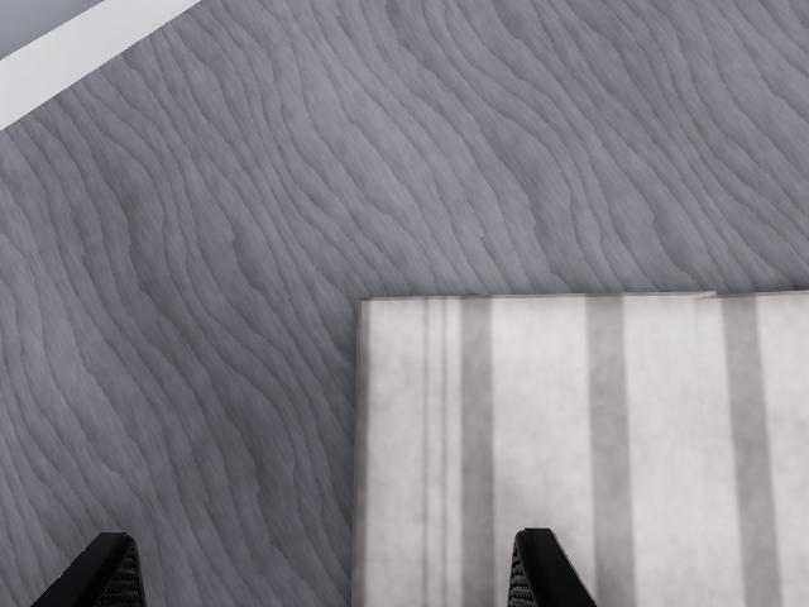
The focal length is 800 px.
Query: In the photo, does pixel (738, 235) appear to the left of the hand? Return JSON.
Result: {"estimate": false}
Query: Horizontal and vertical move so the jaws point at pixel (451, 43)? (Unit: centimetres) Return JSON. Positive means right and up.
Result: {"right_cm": 2.4, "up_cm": 6.9}
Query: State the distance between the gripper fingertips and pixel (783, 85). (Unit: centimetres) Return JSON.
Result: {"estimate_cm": 13.7}
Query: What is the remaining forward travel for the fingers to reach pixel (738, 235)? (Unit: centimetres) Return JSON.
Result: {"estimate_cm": 5.8}
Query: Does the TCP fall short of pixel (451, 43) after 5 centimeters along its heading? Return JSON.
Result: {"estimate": true}
